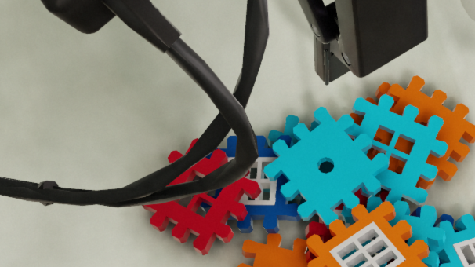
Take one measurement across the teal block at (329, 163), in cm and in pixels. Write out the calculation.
Real span ≈ 4.8 cm
Opposite edges: (287, 200), (365, 133)
Span in pixels = √((365 − 287)² + (200 − 133)²) = 103 px
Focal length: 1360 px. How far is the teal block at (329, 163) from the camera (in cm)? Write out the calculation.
Depth = focal length × real span / span in pixels = 1360 × 4.8 / 103 = 63.4 cm
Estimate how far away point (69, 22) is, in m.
0.344
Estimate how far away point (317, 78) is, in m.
0.688
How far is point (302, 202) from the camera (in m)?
0.648
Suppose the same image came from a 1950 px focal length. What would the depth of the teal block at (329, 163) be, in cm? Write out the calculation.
Depth = focal length × real span / span in pixels = 1950 × 4.8 / 103 = 90.9 cm
